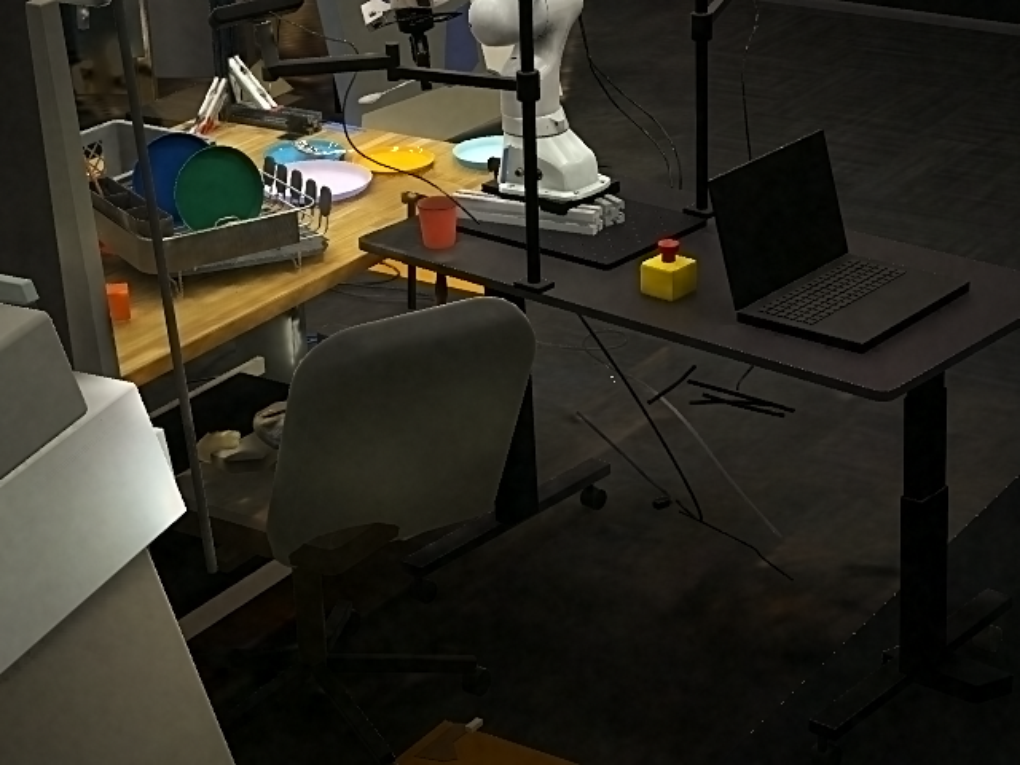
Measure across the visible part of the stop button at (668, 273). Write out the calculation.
Real span ≈ 10.8 cm
Opposite edges: (668, 239), (668, 301)
Apparent span = 301 − 239 = 62 px
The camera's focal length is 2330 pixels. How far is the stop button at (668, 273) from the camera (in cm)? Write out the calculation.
Depth = focal length × real span / apparent span = 2330 × 10.8 / 62 = 405.9 cm
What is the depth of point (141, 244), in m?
4.25
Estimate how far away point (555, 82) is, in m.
4.37
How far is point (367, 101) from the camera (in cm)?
473.1
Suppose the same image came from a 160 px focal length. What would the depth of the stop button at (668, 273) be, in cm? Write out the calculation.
Depth = focal length × real span / apparent span = 160 × 10.8 / 62 = 27.9 cm
